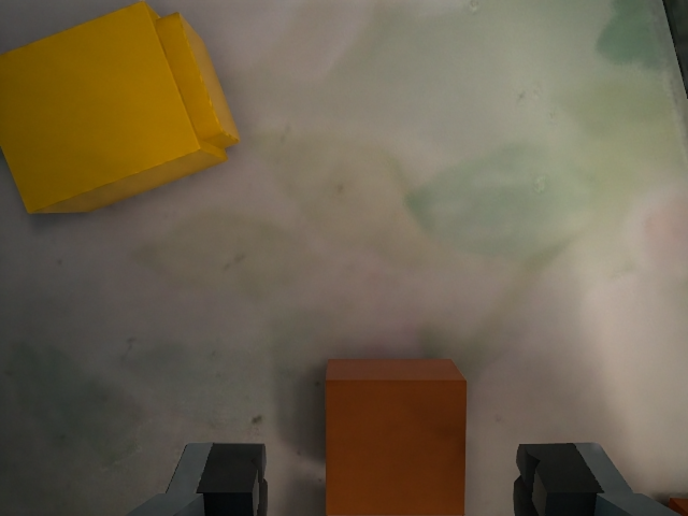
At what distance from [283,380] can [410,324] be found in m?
0.04

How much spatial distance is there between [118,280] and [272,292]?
40mm

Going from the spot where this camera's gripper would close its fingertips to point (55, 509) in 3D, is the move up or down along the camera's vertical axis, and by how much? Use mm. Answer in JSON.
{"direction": "down", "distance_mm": 25}

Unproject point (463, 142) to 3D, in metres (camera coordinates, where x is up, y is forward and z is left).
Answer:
(0.029, 0.157, -0.030)

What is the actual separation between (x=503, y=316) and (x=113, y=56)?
110 mm

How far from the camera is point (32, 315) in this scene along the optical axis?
0.16 m

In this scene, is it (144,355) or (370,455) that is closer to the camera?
(370,455)

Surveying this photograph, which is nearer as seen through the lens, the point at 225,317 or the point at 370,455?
the point at 370,455

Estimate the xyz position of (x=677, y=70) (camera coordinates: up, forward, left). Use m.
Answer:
(0.047, 0.156, -0.084)

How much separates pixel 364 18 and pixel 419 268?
0.211ft

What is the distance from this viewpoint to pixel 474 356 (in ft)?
0.53

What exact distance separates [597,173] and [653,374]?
0.06 m

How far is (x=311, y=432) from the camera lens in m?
0.16

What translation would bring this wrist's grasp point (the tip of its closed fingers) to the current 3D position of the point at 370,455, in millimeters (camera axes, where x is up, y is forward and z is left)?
(-3, 16, 3)

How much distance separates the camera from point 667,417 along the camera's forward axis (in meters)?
0.16

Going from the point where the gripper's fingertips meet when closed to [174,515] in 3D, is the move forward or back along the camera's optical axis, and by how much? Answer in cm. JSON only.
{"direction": "back", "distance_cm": 2.6}

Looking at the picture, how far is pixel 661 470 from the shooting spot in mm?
165

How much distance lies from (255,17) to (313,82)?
0.070ft

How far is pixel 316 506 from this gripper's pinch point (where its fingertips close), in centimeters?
5.2

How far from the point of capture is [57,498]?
16.5 centimetres

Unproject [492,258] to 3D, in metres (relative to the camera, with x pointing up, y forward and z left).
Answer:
(0.000, 0.160, -0.038)

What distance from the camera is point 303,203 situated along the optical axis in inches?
6.23

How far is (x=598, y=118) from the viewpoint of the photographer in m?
0.16

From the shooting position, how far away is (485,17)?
154mm
